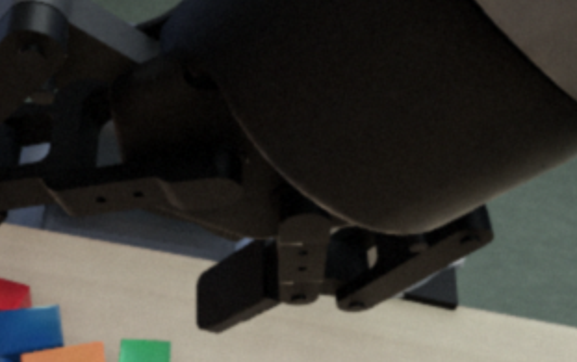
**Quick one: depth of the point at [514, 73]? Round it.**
about 4 in

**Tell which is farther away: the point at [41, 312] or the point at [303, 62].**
the point at [41, 312]

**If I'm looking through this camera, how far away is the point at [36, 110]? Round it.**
about 7 in

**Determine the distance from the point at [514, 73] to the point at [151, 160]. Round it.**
about 3 in

